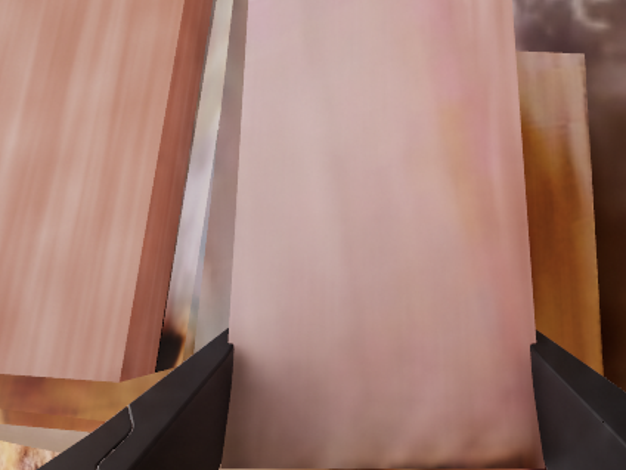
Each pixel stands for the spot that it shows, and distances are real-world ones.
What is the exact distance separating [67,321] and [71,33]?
81 millimetres

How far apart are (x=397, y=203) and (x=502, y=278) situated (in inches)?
1.23

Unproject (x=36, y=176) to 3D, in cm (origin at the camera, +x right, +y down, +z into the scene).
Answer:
(-7.3, -1.6, 13.0)

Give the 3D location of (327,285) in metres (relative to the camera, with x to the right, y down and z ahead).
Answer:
(0.004, 0.012, 0.109)

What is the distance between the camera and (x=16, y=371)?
0.121m

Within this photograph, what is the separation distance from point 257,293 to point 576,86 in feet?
0.674

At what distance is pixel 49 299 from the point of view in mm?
124

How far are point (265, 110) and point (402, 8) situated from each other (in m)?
0.047

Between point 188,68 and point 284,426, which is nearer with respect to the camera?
point 284,426

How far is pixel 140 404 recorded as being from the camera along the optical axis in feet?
0.289

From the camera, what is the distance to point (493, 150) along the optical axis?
0.110m

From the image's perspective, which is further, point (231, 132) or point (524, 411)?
point (231, 132)

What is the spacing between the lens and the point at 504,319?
10.2 centimetres

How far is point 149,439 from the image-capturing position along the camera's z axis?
78mm

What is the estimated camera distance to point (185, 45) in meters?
0.139

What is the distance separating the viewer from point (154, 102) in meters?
0.131

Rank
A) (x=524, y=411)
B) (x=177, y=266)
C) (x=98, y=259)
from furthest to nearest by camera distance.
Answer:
1. (x=177, y=266)
2. (x=98, y=259)
3. (x=524, y=411)

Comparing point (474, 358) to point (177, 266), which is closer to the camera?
point (474, 358)

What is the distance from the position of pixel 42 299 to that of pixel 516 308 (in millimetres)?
118

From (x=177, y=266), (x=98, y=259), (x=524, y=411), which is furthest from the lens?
(x=177, y=266)

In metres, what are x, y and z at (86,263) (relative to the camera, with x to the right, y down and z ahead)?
(-0.057, 0.007, 0.124)

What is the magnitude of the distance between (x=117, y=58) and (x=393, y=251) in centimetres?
9.6

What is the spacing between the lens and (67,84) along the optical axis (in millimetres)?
135
